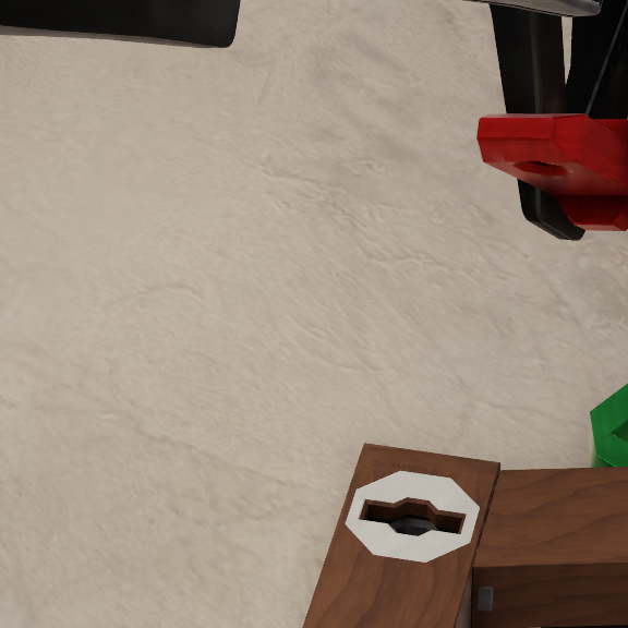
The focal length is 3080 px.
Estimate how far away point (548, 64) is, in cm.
51.1
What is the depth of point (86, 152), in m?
0.683
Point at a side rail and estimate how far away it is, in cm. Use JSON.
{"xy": [403, 576], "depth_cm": 54.7}
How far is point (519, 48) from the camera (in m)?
0.510
